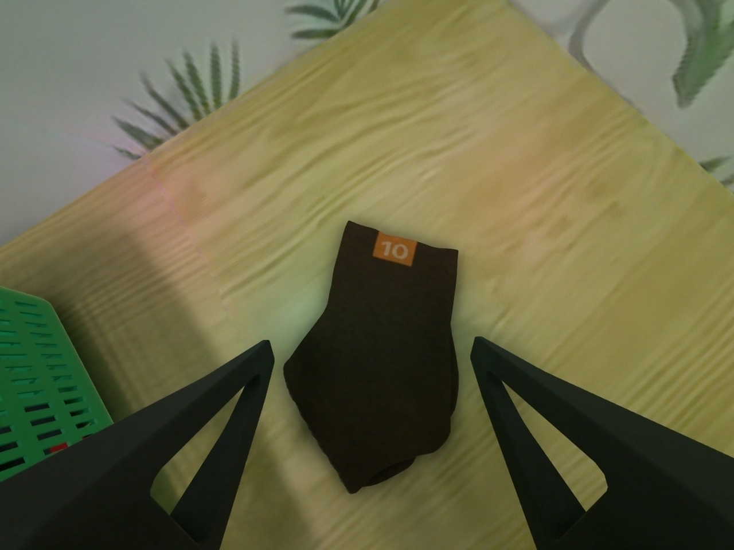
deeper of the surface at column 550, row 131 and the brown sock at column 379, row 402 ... The surface at column 550, row 131
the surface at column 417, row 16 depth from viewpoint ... 20.8 cm
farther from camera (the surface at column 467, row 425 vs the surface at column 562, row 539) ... The surface at column 467, row 425
